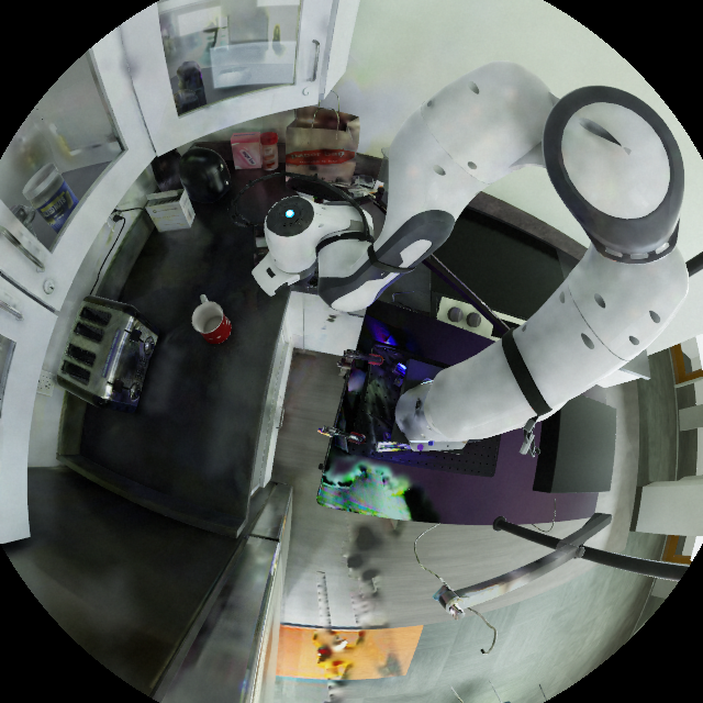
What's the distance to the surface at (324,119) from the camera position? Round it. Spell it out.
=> Seventy centimetres
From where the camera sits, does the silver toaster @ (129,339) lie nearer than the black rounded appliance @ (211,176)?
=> Yep
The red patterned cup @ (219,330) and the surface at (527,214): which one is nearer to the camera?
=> The red patterned cup @ (219,330)
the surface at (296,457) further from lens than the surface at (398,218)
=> Yep
